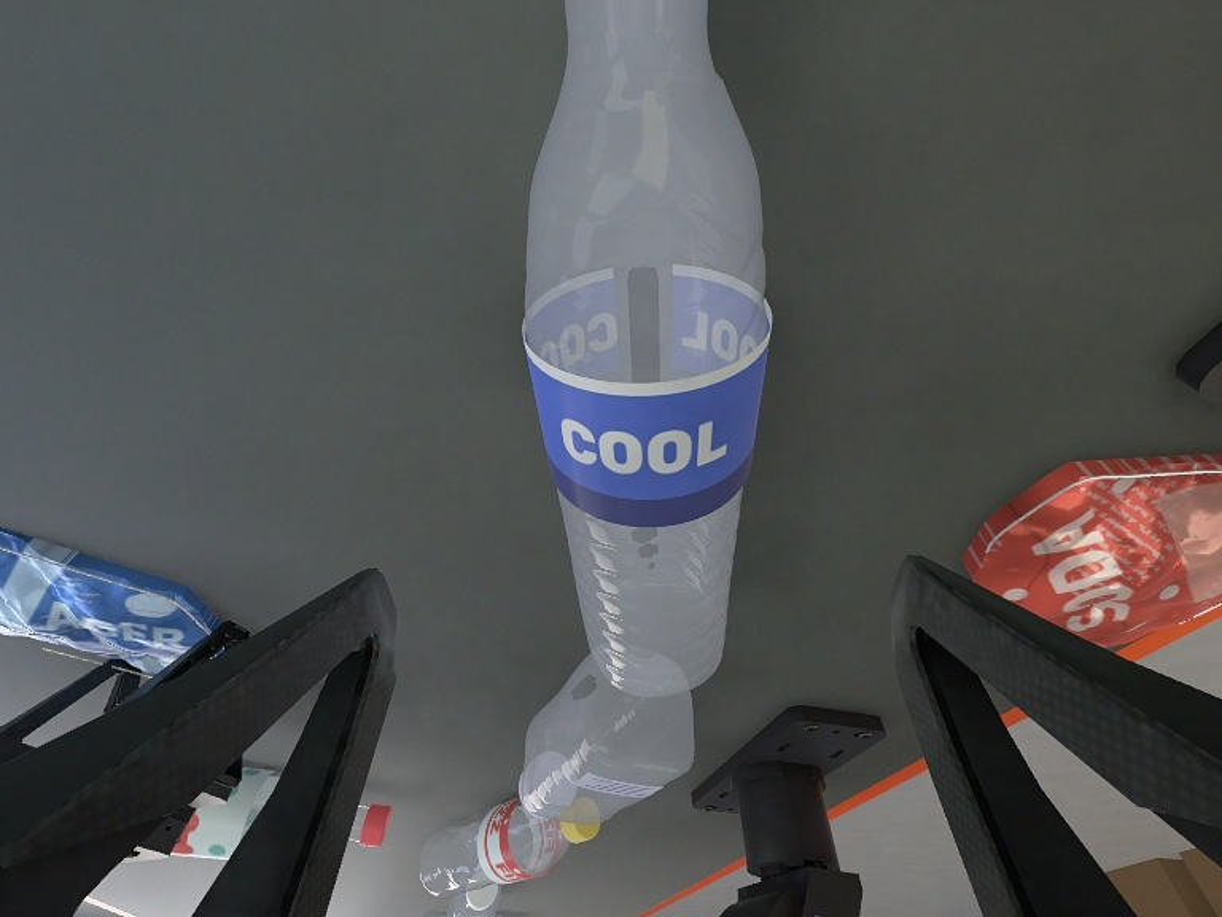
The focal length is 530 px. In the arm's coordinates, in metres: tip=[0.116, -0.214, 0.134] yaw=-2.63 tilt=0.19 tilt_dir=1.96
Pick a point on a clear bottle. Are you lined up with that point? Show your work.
Clear bottle: pixel (657, 193)
Going straight down, the gripper lands at: (633, 464)
Error right in the image ≈ 0.006 m
Error up in the image ≈ 0.057 m
Image right, in the arm's axes = (cos(yaw), sin(yaw)) = (cos(-2.63), sin(-2.63)) = (-0.872, -0.490)
Image up, in the arm's axes = (-sin(yaw), cos(yaw)) = (0.490, -0.872)
Move = error right · image right + error up · image up = 0.006 · (-0.872, -0.490) + 0.057 · (0.490, -0.872) = (0.023, -0.053) m
New position = tip + move = (0.116, -0.214) + (0.023, -0.053) = (0.139, -0.267) m
Length of the move = √(0.023² + (-0.053)²) = 0.058 m
Lined up (within 0.02 m)? 0.058 ≥ 0.02, so no
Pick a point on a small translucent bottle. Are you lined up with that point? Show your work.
Small translucent bottle: pixel (589, 744)
Going straight down, the gripper lands at: (633, 464)
Error right in the image ≈ -0.024 m
Error up in the image ≈ -0.188 m
Image right, in the arm's axes = (cos(yaw), sin(yaw)) = (cos(-2.63), sin(-2.63)) = (-0.872, -0.490)
Image up, in the arm's axes = (-sin(yaw), cos(yaw)) = (0.490, -0.872)
Move = error right · image right + error up · image up = -0.024 · (-0.872, -0.490) + (-0.188) · (0.490, -0.872) = (-0.071, 0.176) m
New position = tip + move = (0.116, -0.214) + (-0.071, 0.176) = (0.045, -0.038) m
Length of the move = √((-0.071)² + 0.176²) = 0.190 m
Lined up (within 0.02 m)? 0.190 ≥ 0.02, so no
